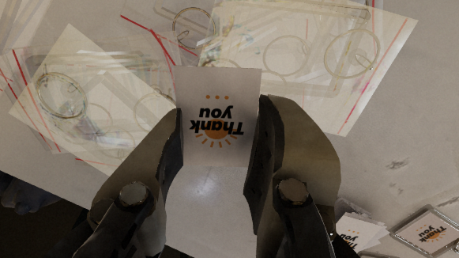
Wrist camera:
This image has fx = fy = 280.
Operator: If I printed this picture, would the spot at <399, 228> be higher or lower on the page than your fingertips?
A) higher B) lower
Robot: B
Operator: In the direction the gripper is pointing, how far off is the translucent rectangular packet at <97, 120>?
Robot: 1.2 centimetres
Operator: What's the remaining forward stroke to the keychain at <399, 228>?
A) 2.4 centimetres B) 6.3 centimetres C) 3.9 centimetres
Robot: A
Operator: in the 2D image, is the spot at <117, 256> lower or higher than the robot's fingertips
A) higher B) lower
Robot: B
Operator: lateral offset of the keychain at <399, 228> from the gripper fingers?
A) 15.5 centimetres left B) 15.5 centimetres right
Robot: B
